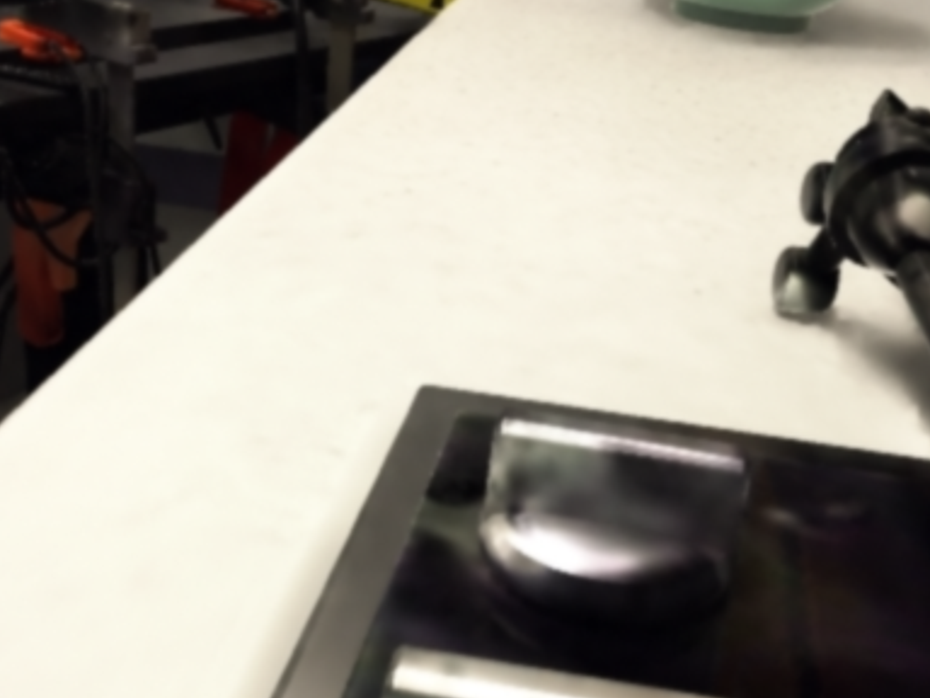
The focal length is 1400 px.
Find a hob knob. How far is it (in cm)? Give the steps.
Pixel: (548, 502)
Edge pixels: (484, 501), (735, 543)
Span in pixels = √((735 - 484)² + (543 - 501)²) = 254 px
Actual span ≈ 4.1 cm
Depth = focal length × actual span / span in pixels = 1400 × 4.1 / 254 = 22.6 cm
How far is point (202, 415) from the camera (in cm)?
27.5
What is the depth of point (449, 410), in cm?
28.0
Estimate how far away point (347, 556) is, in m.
0.227
